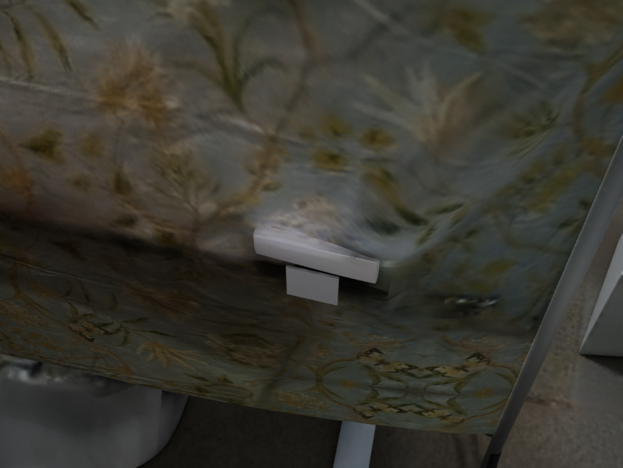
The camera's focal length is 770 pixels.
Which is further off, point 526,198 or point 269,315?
point 269,315

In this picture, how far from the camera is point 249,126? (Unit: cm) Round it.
around 74 cm

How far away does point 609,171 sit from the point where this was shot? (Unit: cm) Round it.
around 70 cm

